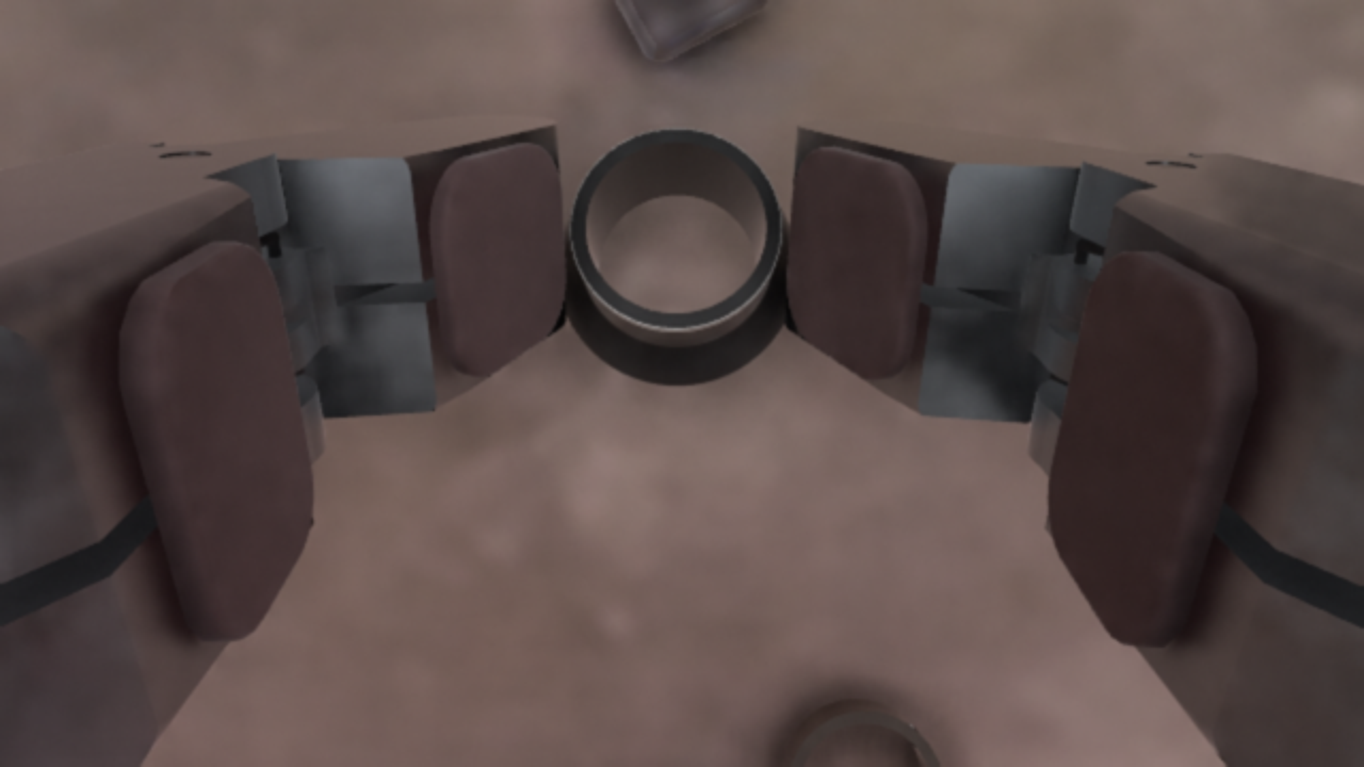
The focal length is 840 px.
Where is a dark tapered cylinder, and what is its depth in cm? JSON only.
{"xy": [670, 339], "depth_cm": 14.1}
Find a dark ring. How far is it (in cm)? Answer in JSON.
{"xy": [830, 712], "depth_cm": 18.4}
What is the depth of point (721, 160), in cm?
14.1
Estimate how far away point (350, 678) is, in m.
0.19
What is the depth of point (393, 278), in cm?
10.3
